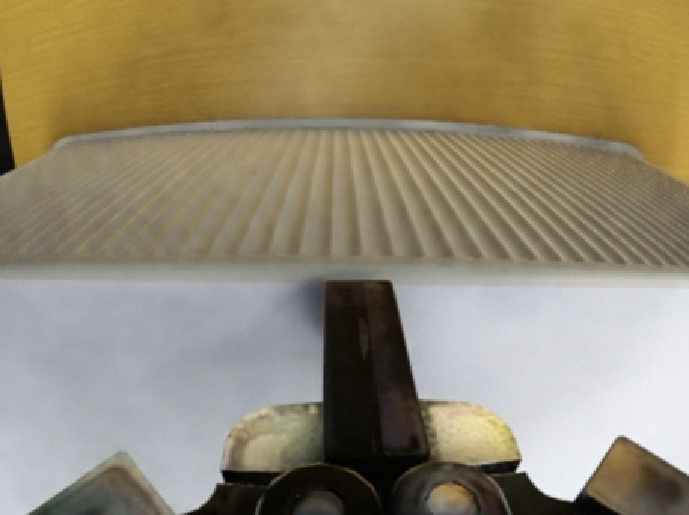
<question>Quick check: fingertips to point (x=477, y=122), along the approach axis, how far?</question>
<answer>around 0.168 meters</answer>
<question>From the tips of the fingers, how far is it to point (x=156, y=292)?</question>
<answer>around 0.040 meters</answer>
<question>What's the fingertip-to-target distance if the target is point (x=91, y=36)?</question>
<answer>around 0.230 meters</answer>
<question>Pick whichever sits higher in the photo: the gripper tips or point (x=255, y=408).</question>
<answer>the gripper tips</answer>
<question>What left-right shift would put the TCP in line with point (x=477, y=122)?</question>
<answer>right by 0.075 meters</answer>
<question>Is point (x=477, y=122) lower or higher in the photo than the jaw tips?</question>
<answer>higher</answer>
